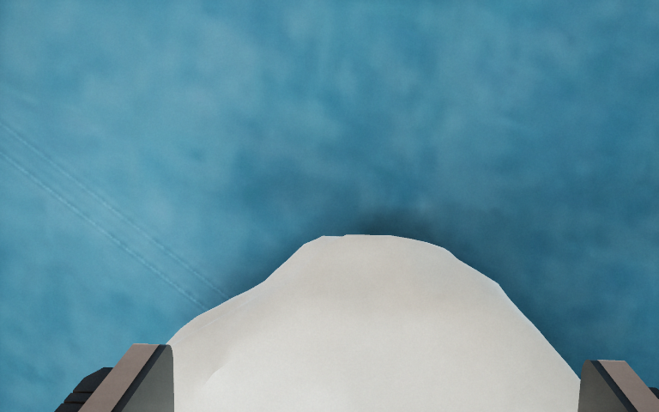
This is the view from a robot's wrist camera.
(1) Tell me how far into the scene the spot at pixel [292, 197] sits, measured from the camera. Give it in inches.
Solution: 11.7
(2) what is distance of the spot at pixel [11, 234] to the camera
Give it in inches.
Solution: 12.1
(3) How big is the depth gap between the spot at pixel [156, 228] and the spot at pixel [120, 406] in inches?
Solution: 7.3
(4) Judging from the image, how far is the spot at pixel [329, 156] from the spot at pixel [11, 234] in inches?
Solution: 5.2
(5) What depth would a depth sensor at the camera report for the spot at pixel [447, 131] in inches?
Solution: 11.3
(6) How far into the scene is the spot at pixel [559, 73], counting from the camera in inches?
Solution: 11.0
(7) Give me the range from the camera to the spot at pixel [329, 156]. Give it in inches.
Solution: 11.5
